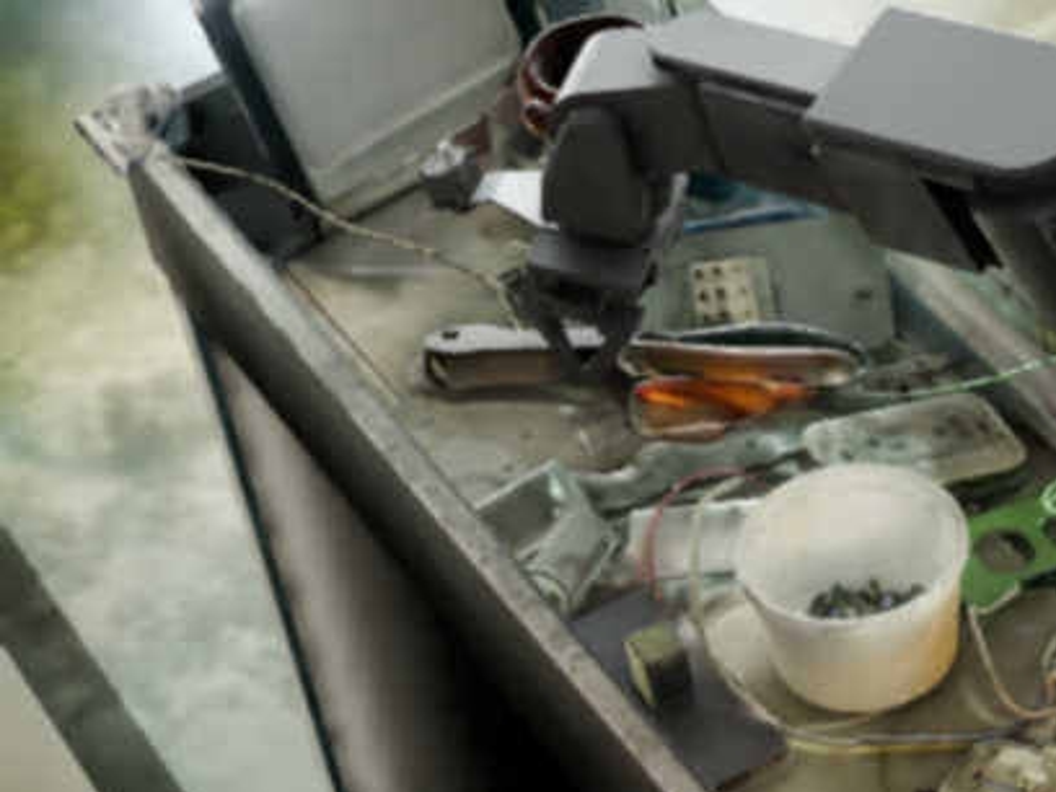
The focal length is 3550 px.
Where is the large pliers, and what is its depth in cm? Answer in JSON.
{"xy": [749, 342], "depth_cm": 199.0}
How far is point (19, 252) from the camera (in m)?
3.753
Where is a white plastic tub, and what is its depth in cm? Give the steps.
Position in the image: (904, 653)
Edge pixels: (850, 463), (850, 711)
Size in pixels = 711 - 463 = 248 px
Real size ≈ 13.0 cm
Depth = focal length × real size / size in pixels = 3550 × 13.0 / 248 = 186.1 cm
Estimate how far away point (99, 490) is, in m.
3.439
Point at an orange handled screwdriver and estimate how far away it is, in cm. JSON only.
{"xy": [679, 412], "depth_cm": 197.1}
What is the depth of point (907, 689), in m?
1.800
